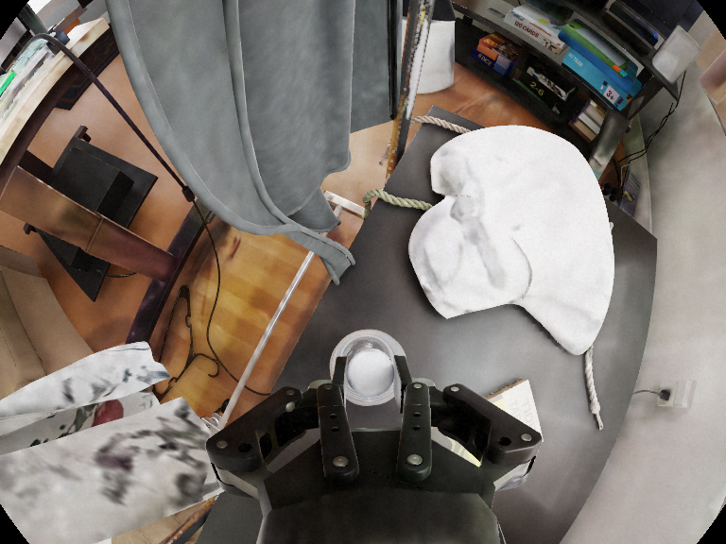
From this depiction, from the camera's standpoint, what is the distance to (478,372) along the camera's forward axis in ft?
1.17

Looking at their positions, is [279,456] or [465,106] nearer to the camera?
[279,456]

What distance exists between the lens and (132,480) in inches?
3.07

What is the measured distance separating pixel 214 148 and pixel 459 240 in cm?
29.1

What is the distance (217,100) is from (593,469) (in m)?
0.64

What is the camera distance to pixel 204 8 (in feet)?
0.21

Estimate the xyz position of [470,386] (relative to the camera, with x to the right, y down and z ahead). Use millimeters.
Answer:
(141, 151, 353)

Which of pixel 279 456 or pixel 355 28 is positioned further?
pixel 279 456

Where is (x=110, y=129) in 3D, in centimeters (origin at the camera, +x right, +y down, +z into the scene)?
(-134.3, -75.5, 103.9)

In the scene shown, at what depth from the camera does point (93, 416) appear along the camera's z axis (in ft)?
0.47

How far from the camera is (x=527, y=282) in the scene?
368 mm

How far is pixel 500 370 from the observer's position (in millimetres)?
358

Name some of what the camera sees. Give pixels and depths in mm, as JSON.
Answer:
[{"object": "hanger", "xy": [191, 357], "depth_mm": 787}, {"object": "white cloth", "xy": [515, 223], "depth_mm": 347}, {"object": "clothes rack", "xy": [414, 65], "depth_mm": 276}, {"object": "twisted cord", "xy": [589, 372], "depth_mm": 343}]

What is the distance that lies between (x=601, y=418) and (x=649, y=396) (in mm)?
499

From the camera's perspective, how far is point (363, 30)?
23.3 cm

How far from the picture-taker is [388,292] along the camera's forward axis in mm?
384

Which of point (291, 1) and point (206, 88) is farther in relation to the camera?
point (291, 1)

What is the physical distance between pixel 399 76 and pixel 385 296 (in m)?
0.28
